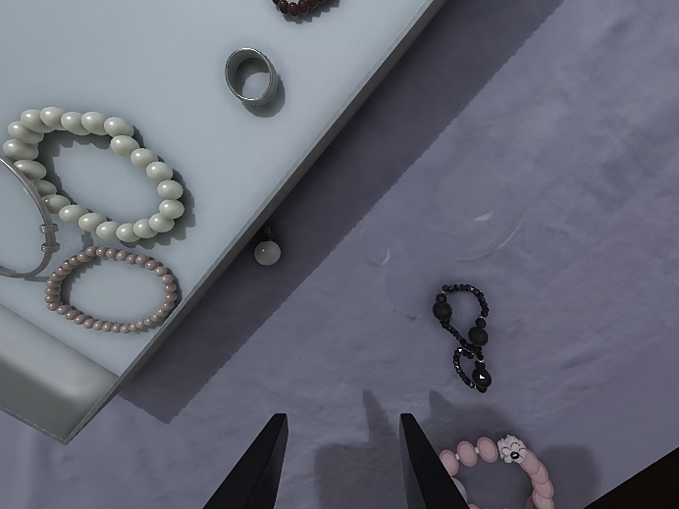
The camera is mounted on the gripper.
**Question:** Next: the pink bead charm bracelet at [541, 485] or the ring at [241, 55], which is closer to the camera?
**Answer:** ring

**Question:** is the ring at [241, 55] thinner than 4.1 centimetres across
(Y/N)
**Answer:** Y

